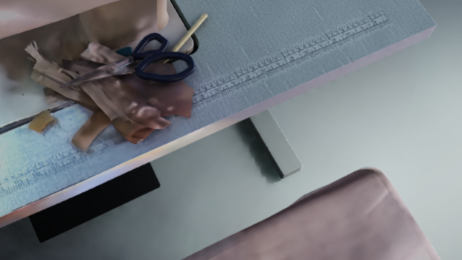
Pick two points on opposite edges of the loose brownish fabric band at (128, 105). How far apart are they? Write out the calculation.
Actual span ~ 3.6 cm
Opposite edges: (123, 113), (139, 93)
Span in pixels = sqrt((139 - 123)**2 + (113 - 93)**2) = 26 px
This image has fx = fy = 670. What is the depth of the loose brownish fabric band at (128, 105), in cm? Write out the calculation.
Depth = focal length * actual span / span in pixels = 670 * 3.6 / 26 = 92.8 cm
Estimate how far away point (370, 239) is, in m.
1.15
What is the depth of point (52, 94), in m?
0.94
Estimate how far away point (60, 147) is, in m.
0.91
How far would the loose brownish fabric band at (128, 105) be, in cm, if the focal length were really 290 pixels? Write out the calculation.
Depth = focal length * actual span / span in pixels = 290 * 3.6 / 26 = 40.2 cm
